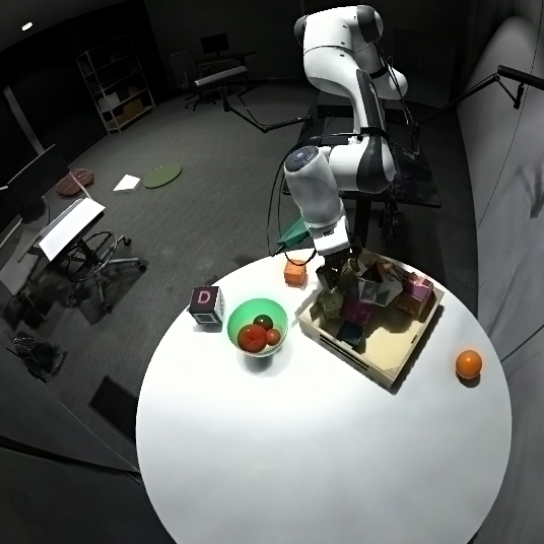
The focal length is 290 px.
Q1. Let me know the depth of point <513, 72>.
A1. Approx. 52.6cm.

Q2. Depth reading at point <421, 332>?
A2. Approx. 63.8cm.

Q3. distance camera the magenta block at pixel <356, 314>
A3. Approx. 66.1cm.

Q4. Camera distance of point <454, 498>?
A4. Approx. 41.5cm.

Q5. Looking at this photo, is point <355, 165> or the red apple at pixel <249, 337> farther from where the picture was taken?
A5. The red apple at pixel <249, 337>.

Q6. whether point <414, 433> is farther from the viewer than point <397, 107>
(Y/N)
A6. N.

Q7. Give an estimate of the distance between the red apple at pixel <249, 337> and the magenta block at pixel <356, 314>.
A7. Approx. 25.8cm.

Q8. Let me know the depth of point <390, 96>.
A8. Approx. 78.2cm.

